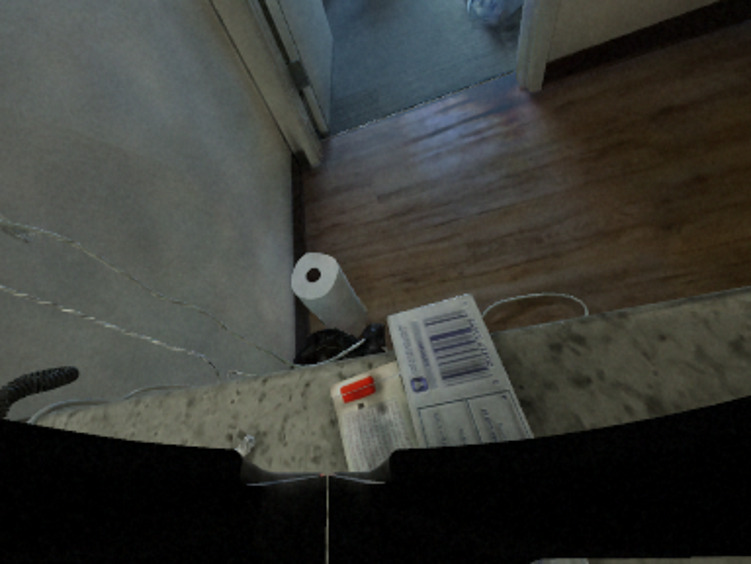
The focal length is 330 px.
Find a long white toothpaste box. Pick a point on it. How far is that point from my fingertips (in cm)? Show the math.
Where the fingertips would meet: pixel (327, 492), depth ≈ 7.5 cm
Long white toothpaste box: pixel (441, 357), depth ≈ 11.7 cm
Ahead = object depth - fingertip depth = 11.7 - 7.5 = 4.2 cm
Right of the fingertips ≈ 4.0 cm
Down from the fingertips ≈ -2.1 cm
Straight-line distance = sqrt(ahead^2 + right^2 + down^2) = sqrt(4.2^2 + 4.0^2 + (-2.1)^2) = 6.2 cm
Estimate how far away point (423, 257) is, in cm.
114.3
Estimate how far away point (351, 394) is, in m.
0.15
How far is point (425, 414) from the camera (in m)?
0.11
